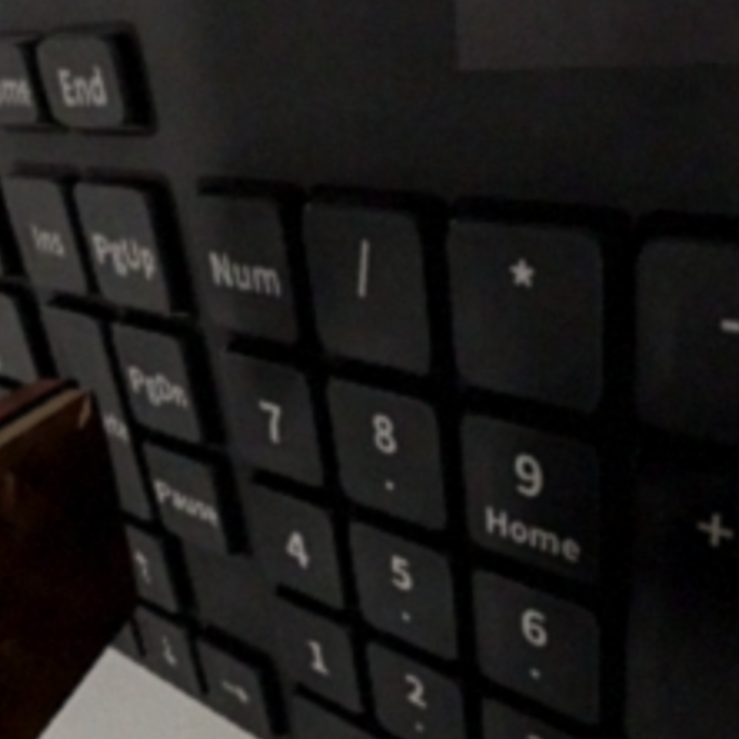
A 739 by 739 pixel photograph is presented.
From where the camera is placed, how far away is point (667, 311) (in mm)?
60

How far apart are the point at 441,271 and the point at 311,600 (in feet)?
0.20

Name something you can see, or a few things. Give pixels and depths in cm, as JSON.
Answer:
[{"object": "dark grey keyboard", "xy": [710, 111], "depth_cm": 5.5}]

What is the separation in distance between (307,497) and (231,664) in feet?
0.16

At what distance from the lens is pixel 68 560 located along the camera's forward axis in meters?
0.07

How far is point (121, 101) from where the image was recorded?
100mm

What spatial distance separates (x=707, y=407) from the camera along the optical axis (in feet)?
0.20

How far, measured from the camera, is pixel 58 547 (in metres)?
0.07

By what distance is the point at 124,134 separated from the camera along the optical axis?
0.11 meters

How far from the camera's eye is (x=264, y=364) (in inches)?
3.91

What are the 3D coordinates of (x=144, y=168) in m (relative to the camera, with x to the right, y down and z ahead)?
(-0.027, -0.025, 0.107)

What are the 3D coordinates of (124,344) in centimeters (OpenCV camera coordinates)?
(-3.4, -0.3, 12.1)

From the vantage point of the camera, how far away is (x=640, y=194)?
0.202 feet

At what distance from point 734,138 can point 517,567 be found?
0.05 m

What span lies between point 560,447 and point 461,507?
0.76 inches
